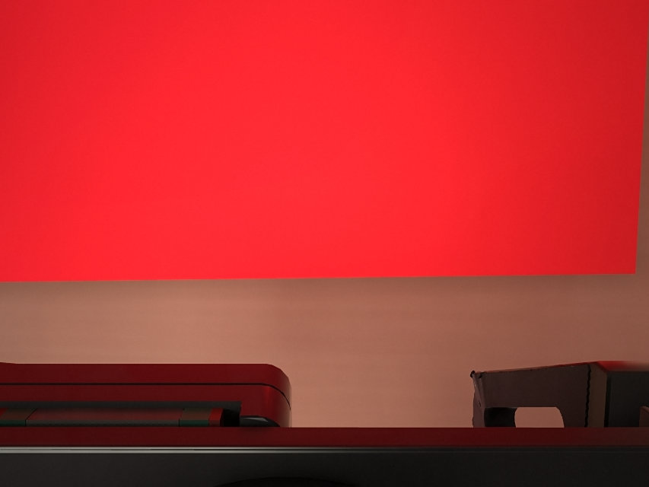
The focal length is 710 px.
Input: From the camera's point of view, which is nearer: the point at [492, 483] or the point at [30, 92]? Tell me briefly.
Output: The closer one is the point at [492, 483].
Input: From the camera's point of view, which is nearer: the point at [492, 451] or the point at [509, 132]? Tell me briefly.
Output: The closer one is the point at [492, 451].
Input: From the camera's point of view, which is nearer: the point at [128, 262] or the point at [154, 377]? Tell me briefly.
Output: The closer one is the point at [154, 377].
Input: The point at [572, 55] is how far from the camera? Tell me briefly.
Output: Roughly 23.9 cm from the viewpoint.
